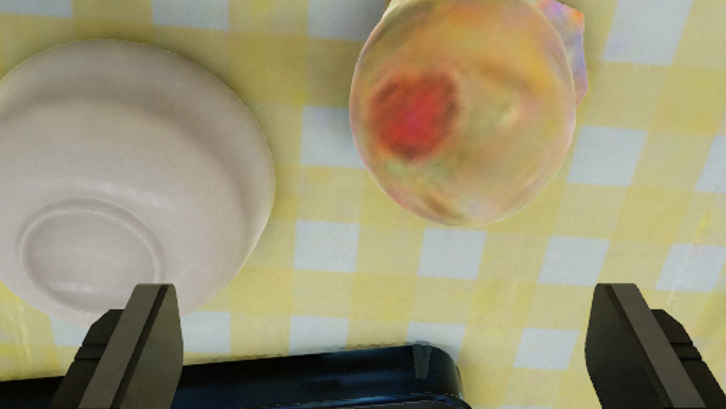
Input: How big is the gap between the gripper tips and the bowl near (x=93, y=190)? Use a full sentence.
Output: Distance from the claw tips to the bowl near (x=93, y=190) is estimated at 125 mm.
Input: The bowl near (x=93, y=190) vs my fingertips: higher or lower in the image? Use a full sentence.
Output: In the image, the bowl near (x=93, y=190) appears higher than the fingertips.
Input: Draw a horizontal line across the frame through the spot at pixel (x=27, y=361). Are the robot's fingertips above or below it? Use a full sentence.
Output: In the frame, the robot's fingertips are above the spot at pixel (x=27, y=361).
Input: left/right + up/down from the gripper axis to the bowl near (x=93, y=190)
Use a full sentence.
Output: To center the bowl near (x=93, y=190) on the tool axis, the gripper moves 92 mm left and 16 mm down.
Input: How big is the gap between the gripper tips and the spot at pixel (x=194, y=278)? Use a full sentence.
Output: Distance from the claw tips to the spot at pixel (x=194, y=278) is estimated at 125 mm.
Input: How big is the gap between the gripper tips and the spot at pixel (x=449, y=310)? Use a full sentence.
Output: Distance from the claw tips to the spot at pixel (x=449, y=310) is estimated at 192 mm.
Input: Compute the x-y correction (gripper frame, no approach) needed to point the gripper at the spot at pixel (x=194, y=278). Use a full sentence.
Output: In the gripper frame, pointing the fingers straight at the spot at pixel (x=194, y=278) calls for a shift of 65 mm left and 56 mm down.
